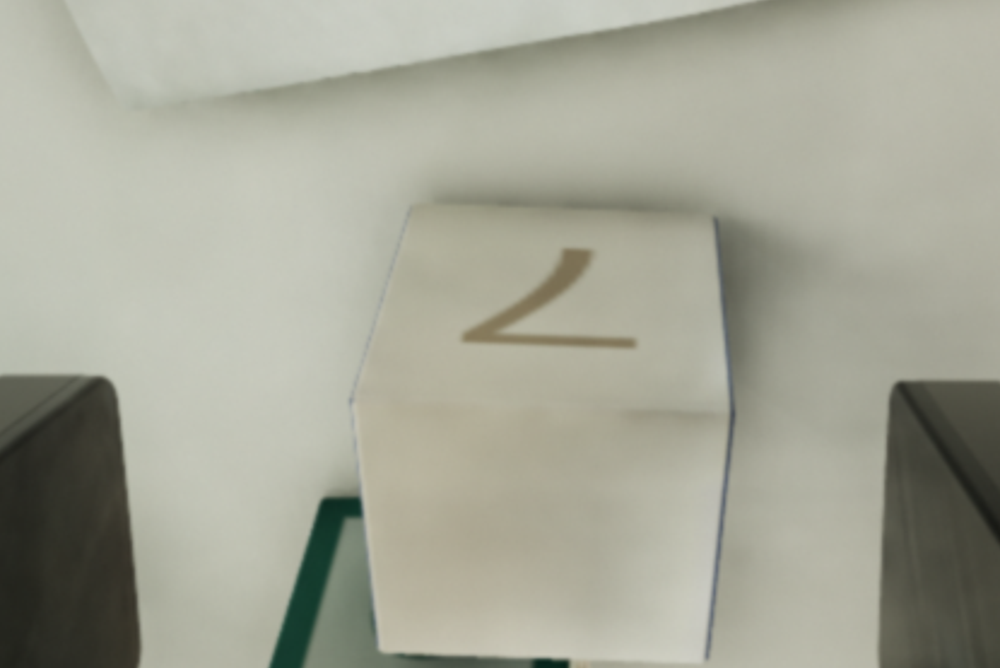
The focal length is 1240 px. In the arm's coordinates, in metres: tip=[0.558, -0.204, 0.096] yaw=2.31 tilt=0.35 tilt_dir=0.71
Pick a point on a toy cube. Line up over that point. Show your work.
Toy cube: at (490, 341)
Going straight down, the gripper lands at: (555, 184)
Error right in the picture ≈ -0.004 m
Error up in the picture ≈ -0.002 m
Picture right, in the arm's axes = (cos(yaw), sin(yaw)) = (cos(2.31), sin(2.31)) = (-0.674, 0.739)
Picture up, in the arm's axes = (-sin(yaw), cos(yaw)) = (-0.739, -0.674)
Move = error right * picture right + error up * picture up = -0.004 * (-0.674, 0.739) + (-0.002) * (-0.739, -0.674) = (0.004, -0.002) m
Target = tip + move = (0.558, -0.204) + (0.004, -0.002) = (0.562, -0.206) m
Distance to move = sqrt(0.004^2 + (-0.002)^2) = 0.004 m
Lined up already (within 0.02 m)? 0.004 < 0.02, so yes
